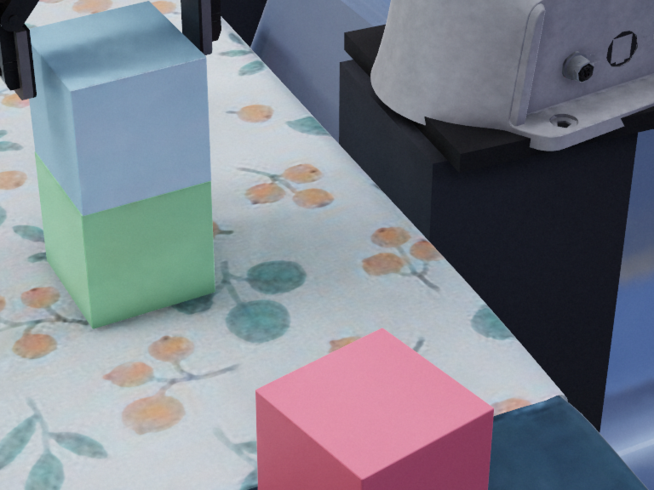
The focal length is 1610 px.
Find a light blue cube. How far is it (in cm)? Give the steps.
Pixel: (87, 118)
Opposite edges: (99, 11), (143, 198)
Apparent span = sqrt((143 - 99)^2 + (198 - 11)^2) = 192 px
True span ≈ 9.8 cm
Depth = focal length * true span / apparent span = 1610 * 9.8 / 192 = 82.2 cm
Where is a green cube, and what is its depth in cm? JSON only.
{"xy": [158, 236], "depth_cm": 81.3}
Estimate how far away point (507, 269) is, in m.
1.02
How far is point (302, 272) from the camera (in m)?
0.86
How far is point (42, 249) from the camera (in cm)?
88.8
